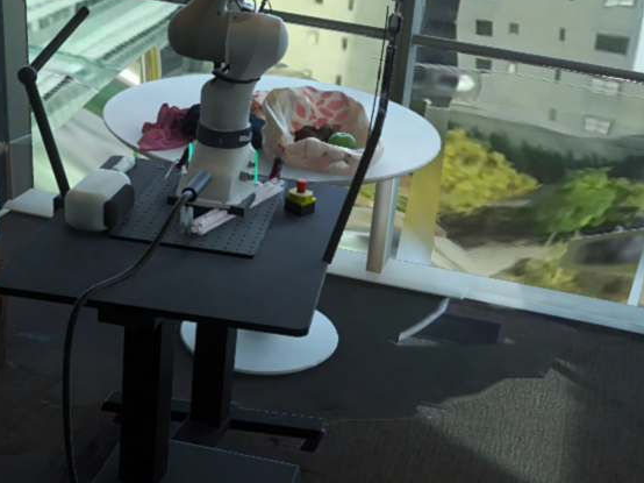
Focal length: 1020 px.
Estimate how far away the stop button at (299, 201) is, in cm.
234.3
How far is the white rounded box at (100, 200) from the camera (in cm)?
226.2
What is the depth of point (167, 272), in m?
2.012
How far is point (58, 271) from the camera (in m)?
1.961
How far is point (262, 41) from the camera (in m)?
2.158
